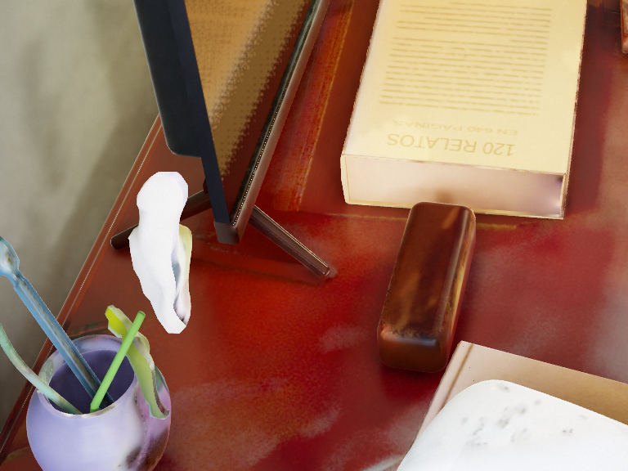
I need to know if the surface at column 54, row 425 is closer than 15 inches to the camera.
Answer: no
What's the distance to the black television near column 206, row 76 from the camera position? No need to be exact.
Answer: 38 inches
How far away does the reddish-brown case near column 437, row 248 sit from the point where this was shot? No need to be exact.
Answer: 42 inches
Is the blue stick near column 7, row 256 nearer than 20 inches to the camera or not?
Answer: no
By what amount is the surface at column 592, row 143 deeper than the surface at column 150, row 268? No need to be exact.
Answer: 12 inches
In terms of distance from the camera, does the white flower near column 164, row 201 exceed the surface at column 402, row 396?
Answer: no
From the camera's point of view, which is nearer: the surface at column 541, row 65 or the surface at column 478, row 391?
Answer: the surface at column 478, row 391
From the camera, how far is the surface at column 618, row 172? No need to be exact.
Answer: 45 inches
